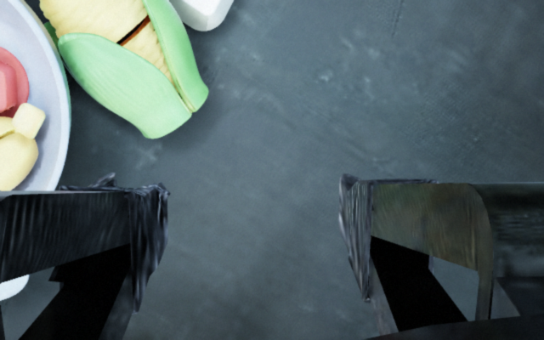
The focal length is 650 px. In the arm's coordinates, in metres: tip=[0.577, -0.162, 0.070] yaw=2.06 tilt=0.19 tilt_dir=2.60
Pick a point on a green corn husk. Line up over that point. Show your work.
Green corn husk: pixel (189, 76)
Spot straight below the gripper: (208, 100)
Offset right in the image: about -0.010 m
Offset up in the image: about 0.015 m
Image right, in the arm's axes = (cos(yaw), sin(yaw)) = (cos(2.06), sin(2.06)) = (-0.470, 0.883)
Image up, in the arm's axes = (-sin(yaw), cos(yaw)) = (-0.883, -0.470)
Move = offset right * image right + offset up * image up = -0.010 * (-0.470, 0.883) + 0.015 * (-0.883, -0.470) = (-0.009, -0.016) m
Target = tip + move = (0.577, -0.162) + (-0.009, -0.016) = (0.568, -0.178) m
Length of the move = sqrt((-0.009)^2 + (-0.016)^2) = 0.018 m
Already lined up (within 0.02 m)? 0.018 < 0.02, so yes
